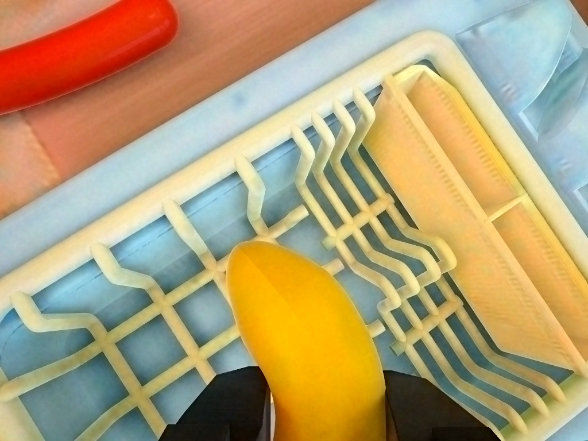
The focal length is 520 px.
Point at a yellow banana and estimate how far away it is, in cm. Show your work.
Pixel: (327, 402)
Opposite edges: (254, 360), (365, 325)
Size in pixels = √((365 - 254)² + (360 - 325)²) = 116 px
True size ≈ 2.8 cm
Distance from the camera = focal length × true size / size in pixels = 520 × 2.8 / 116 = 12.6 cm
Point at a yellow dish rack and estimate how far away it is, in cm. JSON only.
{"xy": [485, 222], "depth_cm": 16.5}
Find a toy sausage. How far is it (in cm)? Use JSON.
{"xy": [120, 46], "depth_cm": 22.8}
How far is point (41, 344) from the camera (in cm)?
18.2
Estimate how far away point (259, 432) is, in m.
0.10
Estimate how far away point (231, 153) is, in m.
0.16
